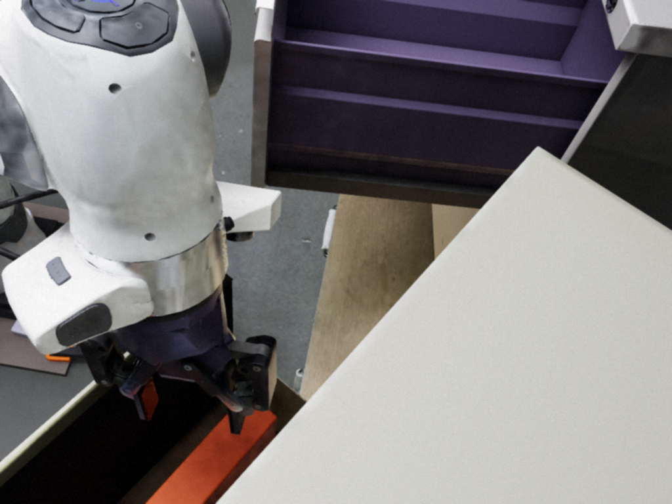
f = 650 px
How far is point (x=338, y=29) from where the picture was taken?
That's 970 millimeters.

Is the distance from the camera to point (x=515, y=16) greater than the distance to point (x=577, y=470)?
Yes.

Is point (x=262, y=281) or is point (x=586, y=61) the farther one from the camera?
Looks like point (x=262, y=281).

Distance from point (x=577, y=470) to point (x=38, y=375)?
About 976 millimeters, straight-line.

